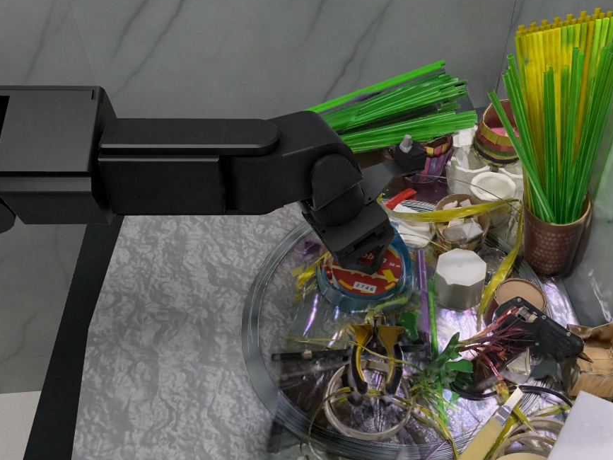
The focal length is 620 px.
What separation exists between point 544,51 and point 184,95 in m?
0.532

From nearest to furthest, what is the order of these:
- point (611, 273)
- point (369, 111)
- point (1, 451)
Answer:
point (611, 273), point (369, 111), point (1, 451)

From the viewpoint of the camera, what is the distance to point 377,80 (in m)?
0.926

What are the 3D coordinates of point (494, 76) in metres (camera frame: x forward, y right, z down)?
(0.933, 0.285, -0.232)

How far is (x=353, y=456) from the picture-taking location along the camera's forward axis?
0.579 meters

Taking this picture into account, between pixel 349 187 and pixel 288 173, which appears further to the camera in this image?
pixel 349 187

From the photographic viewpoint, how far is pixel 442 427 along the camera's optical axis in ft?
1.959

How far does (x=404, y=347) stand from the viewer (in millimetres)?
657

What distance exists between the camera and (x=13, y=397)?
57.43 inches

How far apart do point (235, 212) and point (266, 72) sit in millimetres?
403

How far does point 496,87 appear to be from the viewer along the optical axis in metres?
0.947

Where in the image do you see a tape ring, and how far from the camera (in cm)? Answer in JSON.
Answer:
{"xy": [358, 433], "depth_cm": 58.7}

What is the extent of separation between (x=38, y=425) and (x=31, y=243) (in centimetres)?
58.3

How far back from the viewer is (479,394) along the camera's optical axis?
619mm

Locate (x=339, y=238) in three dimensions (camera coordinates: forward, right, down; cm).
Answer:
(61.2, 3.2, 0.9)

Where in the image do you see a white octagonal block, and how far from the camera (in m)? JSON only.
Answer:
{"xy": [461, 289], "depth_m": 0.674}

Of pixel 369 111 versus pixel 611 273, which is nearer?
pixel 611 273

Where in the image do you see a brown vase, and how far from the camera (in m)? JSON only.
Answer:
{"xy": [560, 243], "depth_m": 0.679}

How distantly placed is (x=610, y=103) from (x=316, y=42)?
1.410ft

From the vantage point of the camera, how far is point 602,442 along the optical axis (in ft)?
1.616
